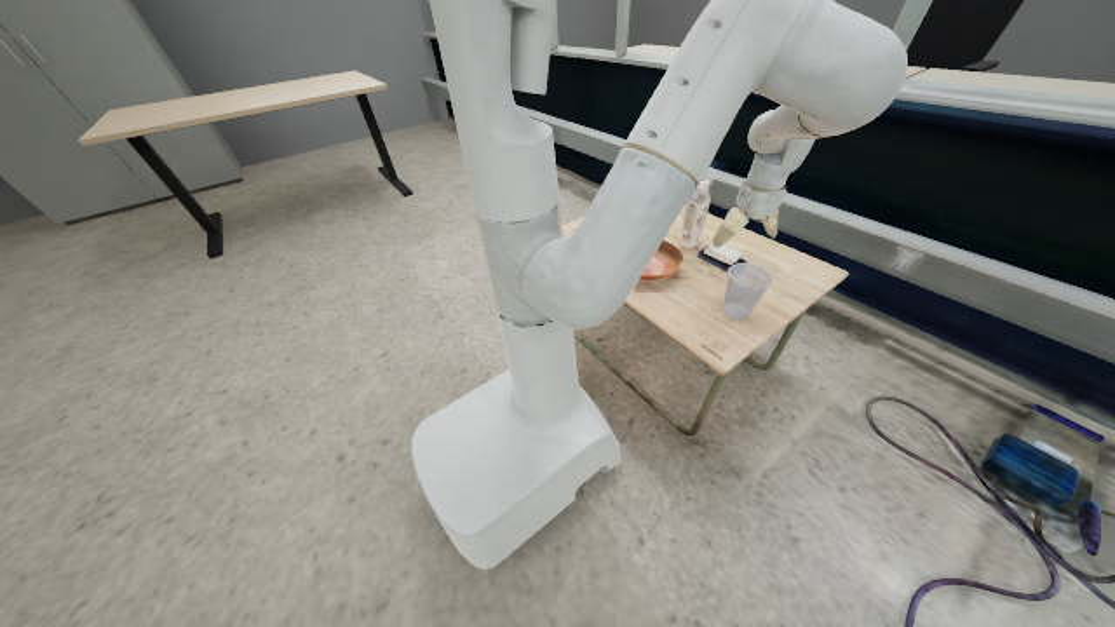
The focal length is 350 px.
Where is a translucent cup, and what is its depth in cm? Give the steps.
Pixel: (737, 307)
Edges: (744, 318), (752, 264)
Size in pixels = sqrt((752 - 744)**2 + (318 - 264)**2) = 55 px
True size ~ 14.2 cm
Depth = focal length * true size / size in pixels = 350 * 14.2 / 55 = 90.4 cm
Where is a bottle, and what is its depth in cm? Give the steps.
Pixel: (694, 216)
Edges: (687, 246), (702, 188)
Size in pixels = sqrt((702 - 687)**2 + (246 - 188)**2) = 60 px
True size ~ 19.1 cm
Depth = focal length * true size / size in pixels = 350 * 19.1 / 60 = 111.4 cm
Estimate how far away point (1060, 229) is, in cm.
103.2
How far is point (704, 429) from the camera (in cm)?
119.0
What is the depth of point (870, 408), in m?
1.196
